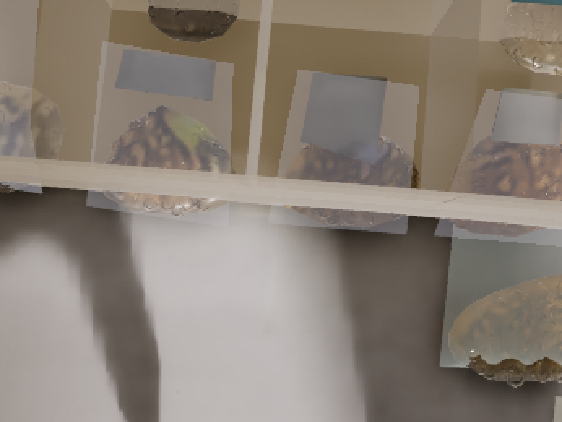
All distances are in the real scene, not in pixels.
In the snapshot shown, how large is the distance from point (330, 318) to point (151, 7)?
9.1 centimetres

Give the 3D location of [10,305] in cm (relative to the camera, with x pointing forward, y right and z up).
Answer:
(12.6, -6.9, -2.4)

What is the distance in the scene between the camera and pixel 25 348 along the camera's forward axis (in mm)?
125

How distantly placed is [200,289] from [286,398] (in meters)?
0.04

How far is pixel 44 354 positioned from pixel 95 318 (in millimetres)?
15

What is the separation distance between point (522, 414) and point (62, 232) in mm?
126

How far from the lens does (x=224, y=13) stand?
0.416ft

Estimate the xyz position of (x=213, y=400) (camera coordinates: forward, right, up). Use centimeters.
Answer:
(12.4, -1.7, -4.8)

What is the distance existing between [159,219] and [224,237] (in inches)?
0.69

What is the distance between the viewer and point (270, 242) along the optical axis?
128 mm

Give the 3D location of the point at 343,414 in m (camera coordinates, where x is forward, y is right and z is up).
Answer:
(0.124, 0.016, -0.052)

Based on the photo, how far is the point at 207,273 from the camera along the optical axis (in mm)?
127

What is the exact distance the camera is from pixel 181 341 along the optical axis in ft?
0.41

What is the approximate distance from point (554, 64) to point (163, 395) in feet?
0.43

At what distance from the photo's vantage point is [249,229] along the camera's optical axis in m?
0.13

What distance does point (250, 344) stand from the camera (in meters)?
0.12

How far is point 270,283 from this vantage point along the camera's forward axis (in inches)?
4.99

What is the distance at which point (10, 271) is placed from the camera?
127 millimetres
